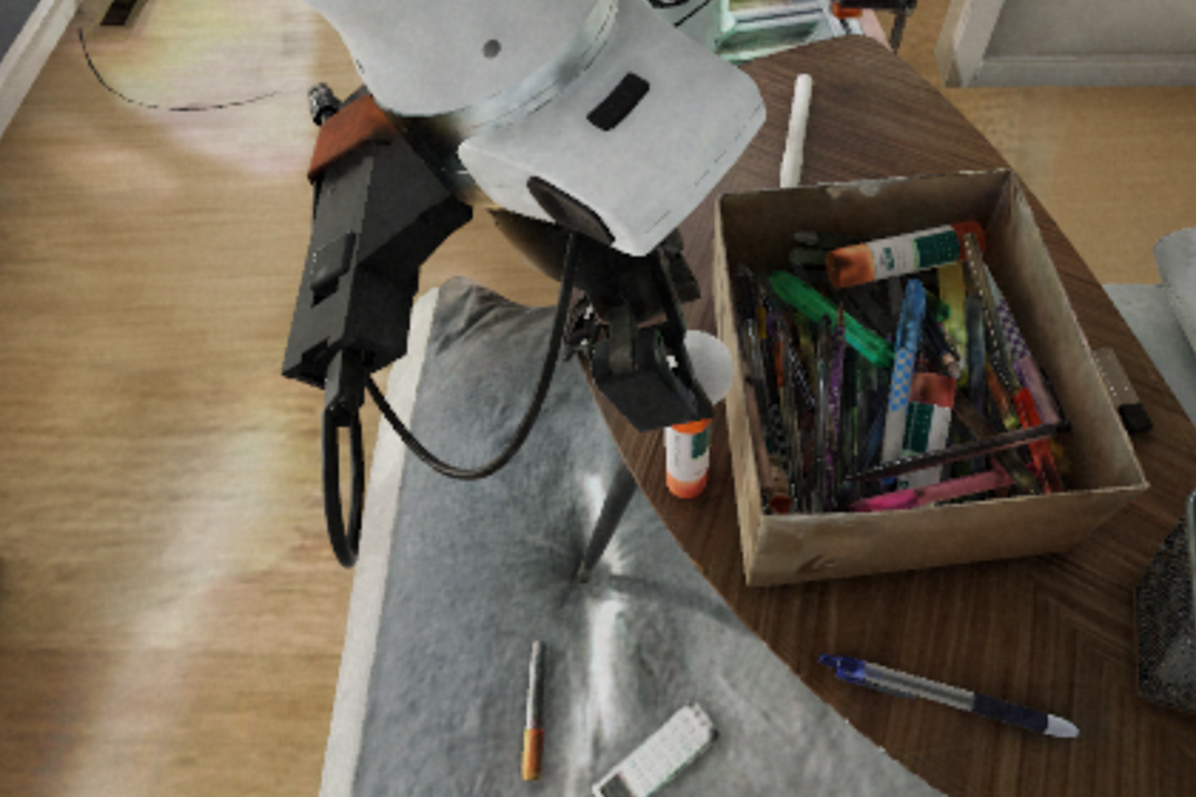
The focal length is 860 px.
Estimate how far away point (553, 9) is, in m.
0.247
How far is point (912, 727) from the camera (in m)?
0.476
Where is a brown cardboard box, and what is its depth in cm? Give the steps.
Pixel: (1029, 291)
Endpoints: (907, 176), (950, 563)
Span in the image = √((950 - 907)² + (563 - 176)²) = 389 px
Real span ≈ 25.0 cm
Distance from the camera = focal length · real span / span in the image = 860 · 25.0 / 389 = 55.3 cm
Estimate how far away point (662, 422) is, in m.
0.376
